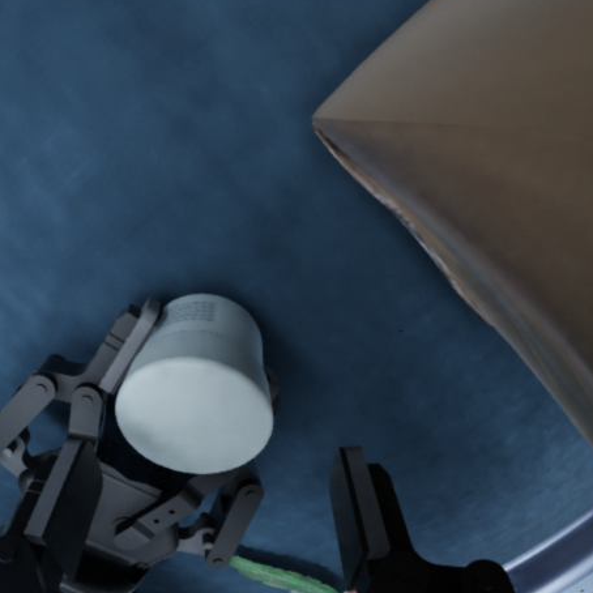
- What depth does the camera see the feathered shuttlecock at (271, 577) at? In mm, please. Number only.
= 259
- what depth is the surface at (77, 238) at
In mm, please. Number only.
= 156
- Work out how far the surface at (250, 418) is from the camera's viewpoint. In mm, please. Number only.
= 133
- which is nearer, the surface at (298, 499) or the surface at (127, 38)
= surface at (127, 38)
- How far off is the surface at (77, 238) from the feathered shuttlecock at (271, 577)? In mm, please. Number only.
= 262
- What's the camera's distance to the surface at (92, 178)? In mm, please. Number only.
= 147
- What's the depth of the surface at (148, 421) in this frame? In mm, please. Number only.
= 130
